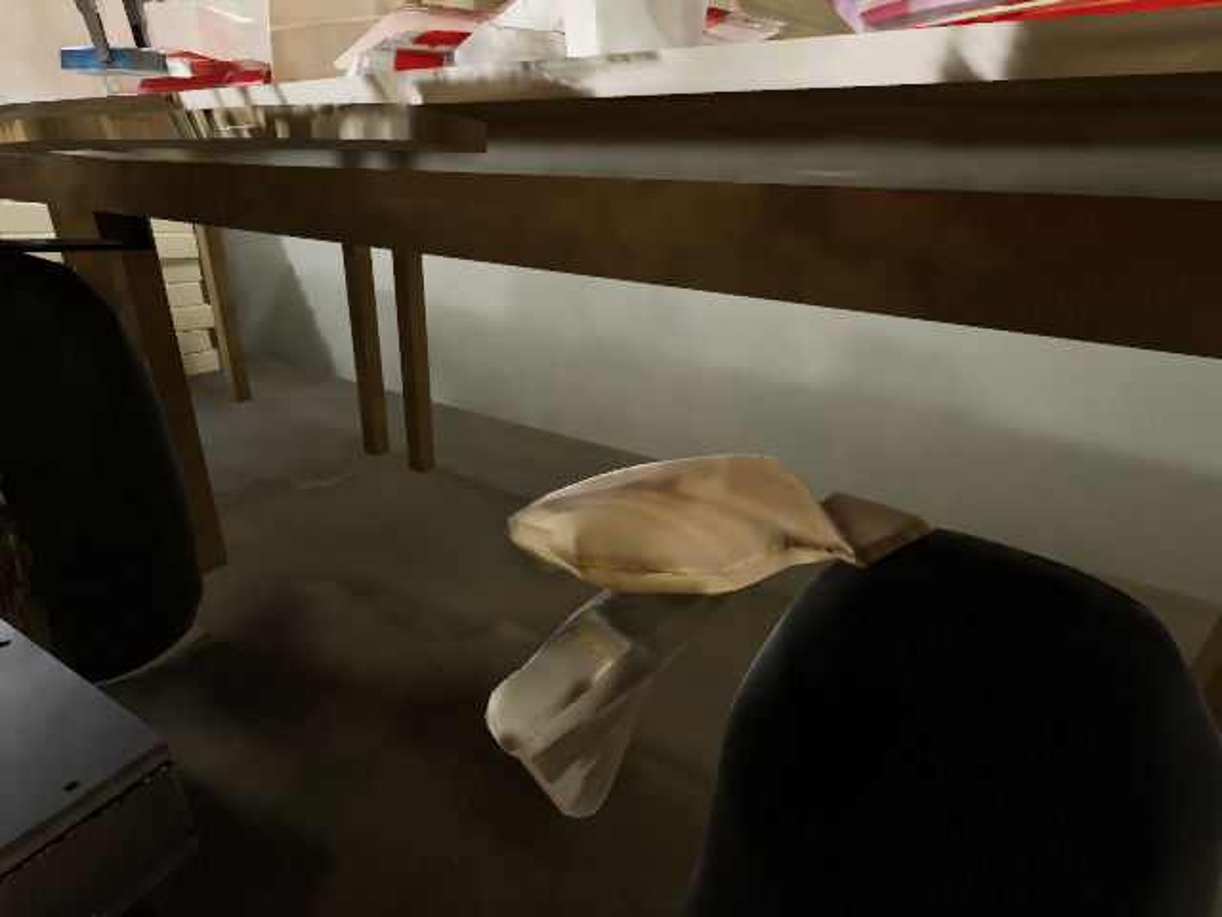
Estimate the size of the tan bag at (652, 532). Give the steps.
Physical span ≈ 13.0 cm
Edges: (519, 547), (888, 506)
Apparent span = sqrt((888 - 519)^2 + (547 - 506)^2) = 371 px
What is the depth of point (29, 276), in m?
0.833
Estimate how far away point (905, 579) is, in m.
0.323
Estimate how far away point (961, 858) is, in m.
0.279
